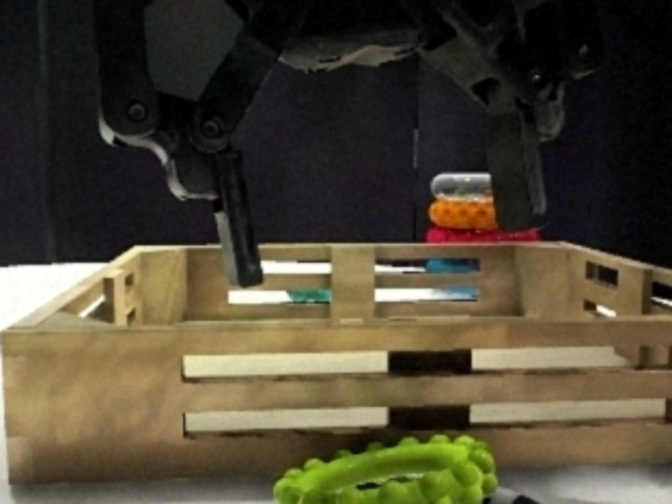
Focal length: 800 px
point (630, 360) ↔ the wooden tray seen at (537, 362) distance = 5.1 cm
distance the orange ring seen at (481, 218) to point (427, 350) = 38.4 cm
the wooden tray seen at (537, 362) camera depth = 43.1 cm
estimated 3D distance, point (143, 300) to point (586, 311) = 28.3 cm
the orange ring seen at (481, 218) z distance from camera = 64.8 cm
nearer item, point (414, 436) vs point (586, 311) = point (414, 436)
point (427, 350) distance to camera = 27.9 cm
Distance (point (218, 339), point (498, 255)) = 32.6 cm
